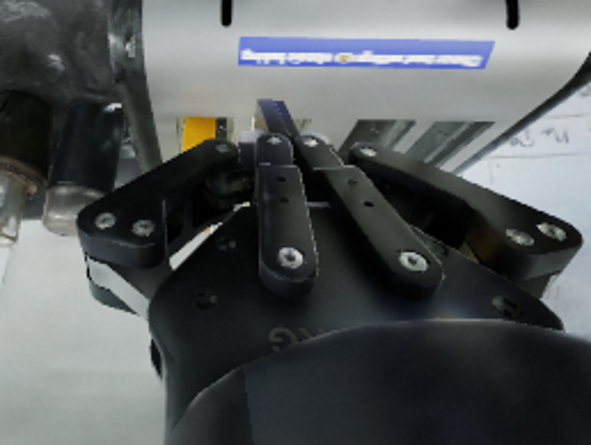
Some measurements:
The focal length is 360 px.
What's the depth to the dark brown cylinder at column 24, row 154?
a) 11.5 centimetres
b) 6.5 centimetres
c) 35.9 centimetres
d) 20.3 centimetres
c)
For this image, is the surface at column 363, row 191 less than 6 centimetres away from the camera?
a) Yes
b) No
b)
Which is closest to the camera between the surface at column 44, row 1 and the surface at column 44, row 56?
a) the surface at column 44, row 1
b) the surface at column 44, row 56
a)
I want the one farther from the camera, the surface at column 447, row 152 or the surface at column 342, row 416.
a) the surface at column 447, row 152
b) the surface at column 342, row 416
a)
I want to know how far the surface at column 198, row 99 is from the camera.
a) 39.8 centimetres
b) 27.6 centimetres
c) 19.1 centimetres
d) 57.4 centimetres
c)
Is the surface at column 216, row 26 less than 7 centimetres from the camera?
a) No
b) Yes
a)
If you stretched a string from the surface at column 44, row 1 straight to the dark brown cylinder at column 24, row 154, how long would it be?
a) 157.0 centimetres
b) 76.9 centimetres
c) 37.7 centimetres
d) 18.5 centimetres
d)
